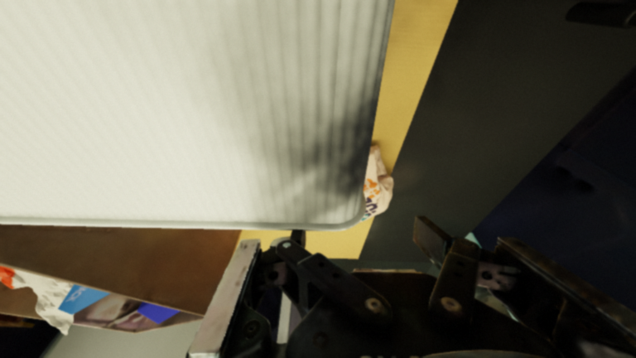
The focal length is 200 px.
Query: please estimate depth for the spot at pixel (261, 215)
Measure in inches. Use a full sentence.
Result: Measured from the camera, the spot at pixel (261, 215) is 5.1 inches away.
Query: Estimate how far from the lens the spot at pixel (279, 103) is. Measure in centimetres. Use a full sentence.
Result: The spot at pixel (279, 103) is at a depth of 8.3 centimetres.
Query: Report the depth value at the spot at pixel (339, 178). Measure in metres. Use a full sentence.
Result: The spot at pixel (339, 178) lies at roughly 0.109 metres from the camera.
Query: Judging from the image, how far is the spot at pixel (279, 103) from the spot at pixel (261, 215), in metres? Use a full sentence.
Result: The real-world distance between the spot at pixel (279, 103) and the spot at pixel (261, 215) is approximately 0.077 metres.
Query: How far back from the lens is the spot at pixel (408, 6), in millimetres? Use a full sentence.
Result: Seen from the camera, the spot at pixel (408, 6) lies at a depth of 270 millimetres.
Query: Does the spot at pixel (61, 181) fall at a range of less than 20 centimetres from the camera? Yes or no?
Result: yes
